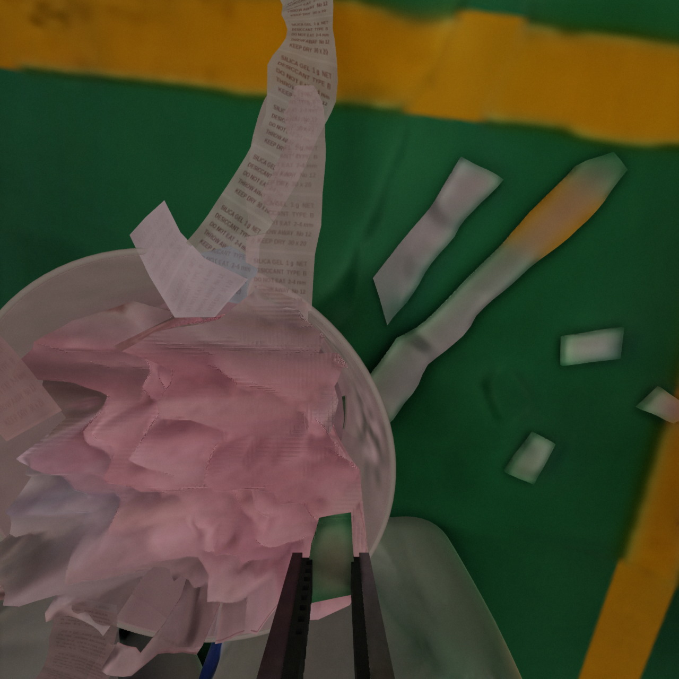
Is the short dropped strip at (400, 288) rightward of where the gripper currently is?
Yes
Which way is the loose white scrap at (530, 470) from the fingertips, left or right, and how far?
Right by 136 mm
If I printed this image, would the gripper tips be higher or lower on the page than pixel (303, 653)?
Higher
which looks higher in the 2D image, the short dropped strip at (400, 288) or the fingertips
The short dropped strip at (400, 288)
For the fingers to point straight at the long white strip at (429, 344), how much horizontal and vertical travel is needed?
Right by 59 mm, up by 80 mm
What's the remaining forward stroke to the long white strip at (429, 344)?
93 mm
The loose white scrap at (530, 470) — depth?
246 mm
